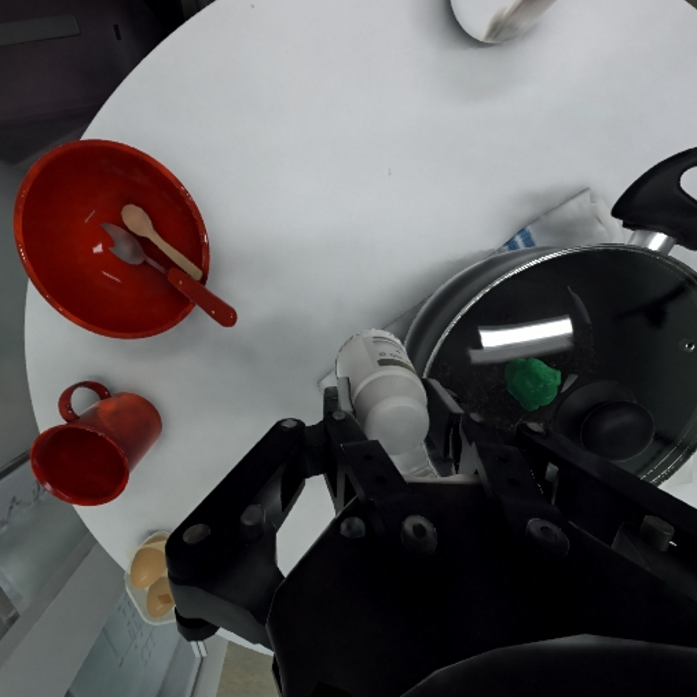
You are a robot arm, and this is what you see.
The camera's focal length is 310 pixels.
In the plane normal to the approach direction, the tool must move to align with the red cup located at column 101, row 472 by 272 mm to the left and 162 mm down.
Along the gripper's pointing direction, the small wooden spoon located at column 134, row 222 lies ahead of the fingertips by 168 mm.
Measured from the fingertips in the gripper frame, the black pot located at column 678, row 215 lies 208 mm to the right, 95 mm up and 75 mm forward.
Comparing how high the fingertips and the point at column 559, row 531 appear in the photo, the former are higher.
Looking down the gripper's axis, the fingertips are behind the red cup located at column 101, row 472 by 135 mm.
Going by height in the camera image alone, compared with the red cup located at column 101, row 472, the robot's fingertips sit higher.
